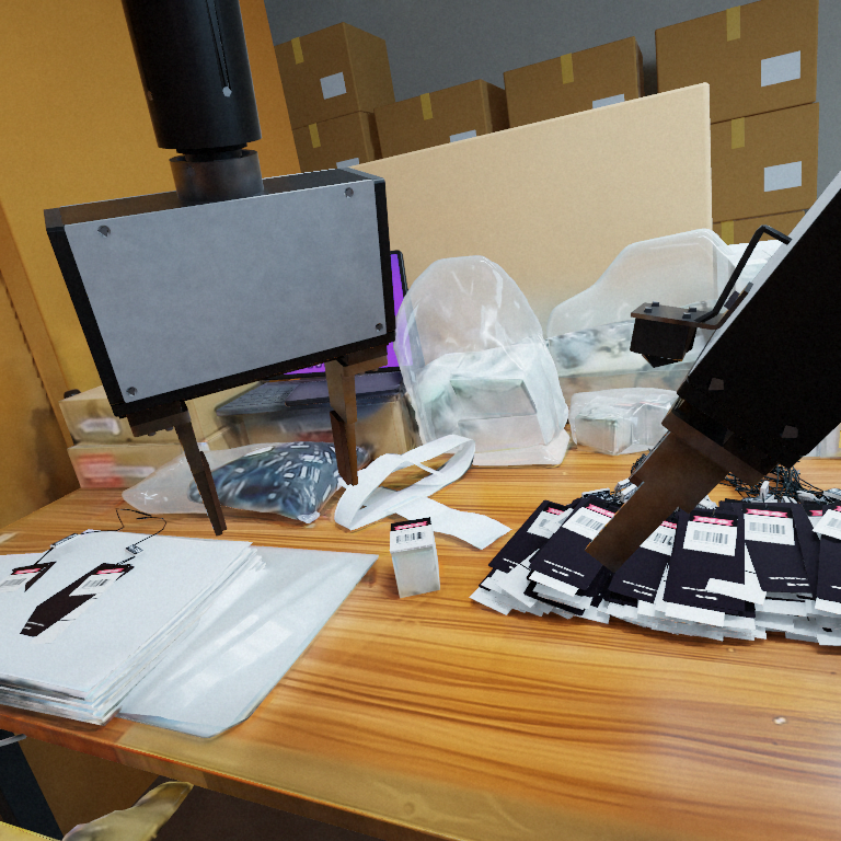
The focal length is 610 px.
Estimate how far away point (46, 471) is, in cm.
115.5
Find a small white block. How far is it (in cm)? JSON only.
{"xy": [405, 537], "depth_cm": 54.3}
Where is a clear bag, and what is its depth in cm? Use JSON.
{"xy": [474, 315], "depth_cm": 73.8}
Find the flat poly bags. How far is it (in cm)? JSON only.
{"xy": [203, 697], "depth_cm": 45.9}
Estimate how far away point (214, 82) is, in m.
0.23
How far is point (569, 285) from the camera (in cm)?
94.4
